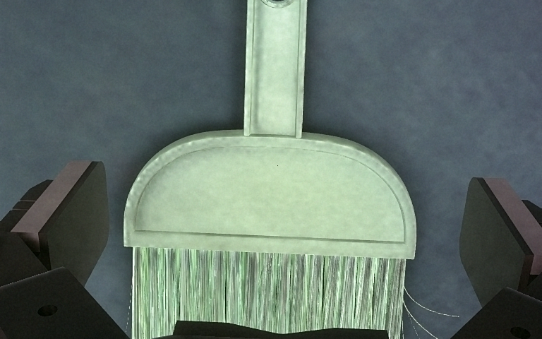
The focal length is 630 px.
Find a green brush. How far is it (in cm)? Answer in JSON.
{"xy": [211, 186], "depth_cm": 24.8}
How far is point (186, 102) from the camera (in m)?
0.243
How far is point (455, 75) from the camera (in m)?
0.235
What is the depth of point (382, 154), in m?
0.249
